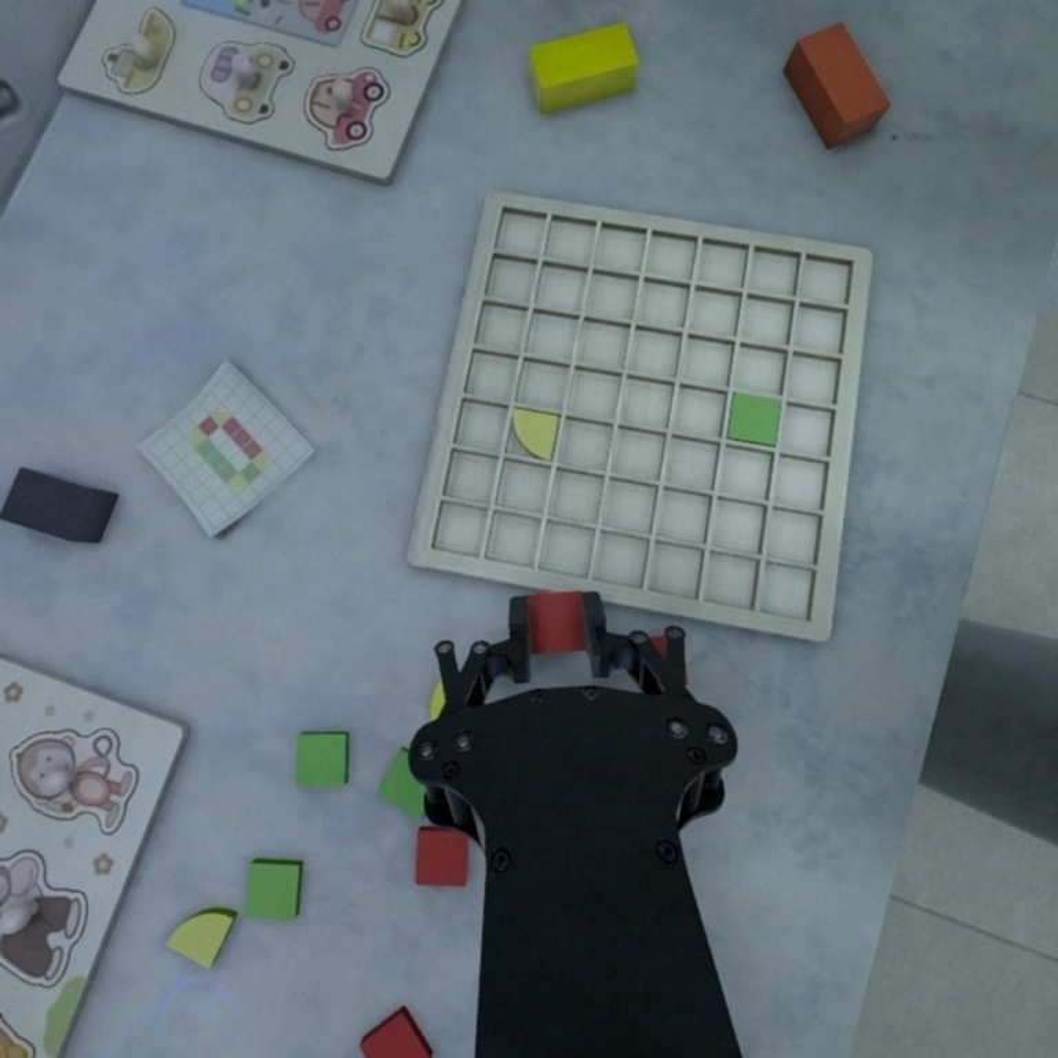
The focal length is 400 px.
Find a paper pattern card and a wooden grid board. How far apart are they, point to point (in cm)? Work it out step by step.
Paper pattern card: at (223, 474), depth ≈ 23.0 cm
Wooden grid board: at (644, 353), depth ≈ 22.9 cm
Difference in the image plane ≈ 24.8 cm
Depth difference = 23.0 − 22.9 = 0.1 cm
Straight-line distance = √(difference in the image plane² + depth difference²) = √(24.8² + 0.1²) = 24.8 cm
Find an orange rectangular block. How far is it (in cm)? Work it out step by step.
Pixel: (816, 66)
Opposite edges: (807, 35), (863, 135)
Span in the image = √((863 − 807)² + (135 − 35)²) = 115 px
True span ≈ 6.4 cm
Distance from the camera = focal length × true span ÷ span in the image = 400 × 6.4 ÷ 115 = 22.3 cm
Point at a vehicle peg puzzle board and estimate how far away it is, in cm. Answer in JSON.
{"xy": [301, 28], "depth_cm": 25.1}
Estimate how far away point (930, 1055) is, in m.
0.845
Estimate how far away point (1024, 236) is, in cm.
23.4
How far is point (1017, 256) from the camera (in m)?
0.232
